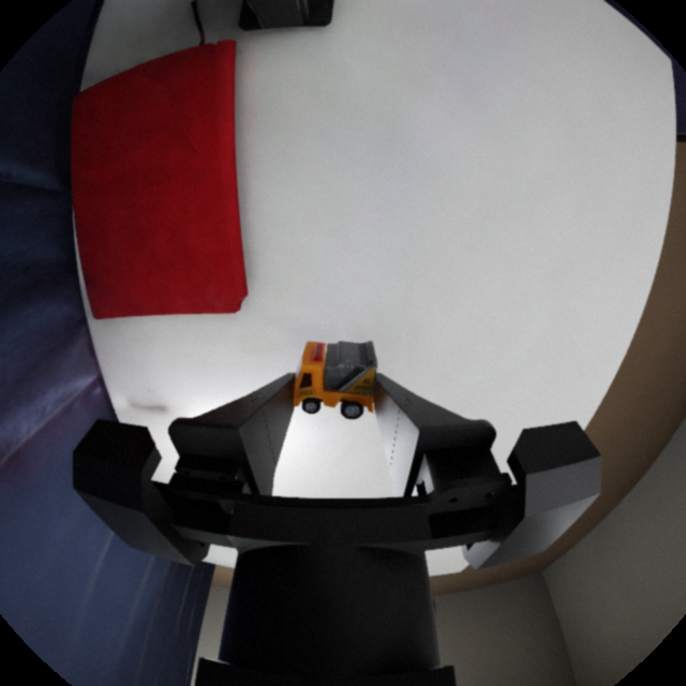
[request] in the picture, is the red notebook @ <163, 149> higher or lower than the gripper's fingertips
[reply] higher
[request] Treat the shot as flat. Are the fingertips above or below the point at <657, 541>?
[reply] above
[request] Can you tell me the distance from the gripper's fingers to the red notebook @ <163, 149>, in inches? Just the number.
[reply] 7.8
